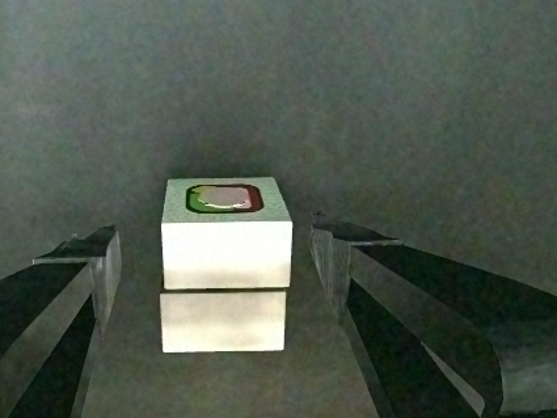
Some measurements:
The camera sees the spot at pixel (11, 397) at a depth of 3 inches.
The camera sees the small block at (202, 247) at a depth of 6 inches.
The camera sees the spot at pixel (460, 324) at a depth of 3 inches.
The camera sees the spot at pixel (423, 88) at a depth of 7 inches.
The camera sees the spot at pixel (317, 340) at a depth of 8 inches.
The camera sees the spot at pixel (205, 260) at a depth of 6 inches.
